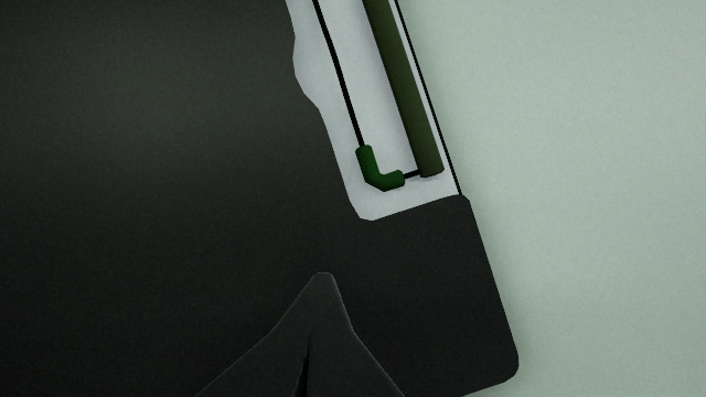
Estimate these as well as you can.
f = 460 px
(1) State the distance between the gripper fingertips and the surface at (280, 66). Use mm.
Solution: From the end effector fingertips to the surface at (280, 66) it is 75 millimetres.
(2) In the wrist cam, what up/down offset separates the end effector's pointing axis from the surface at (52, 35), in mm?
Solution: For the arm to point straight at the surface at (52, 35), its up/down shift in the gripper's own frame is 52 millimetres up.
(3) Relative to the hand, does the surface at (52, 35) fall on the left or right?
Solution: Aligning the TCP with the surface at (52, 35) requires a shift to the left.
(4) left/right distance from the fingertips to the surface at (674, 278)
Use mm.
Solution: The sideways correction needed to align the end effector with the surface at (674, 278) is 120 millimetres right.
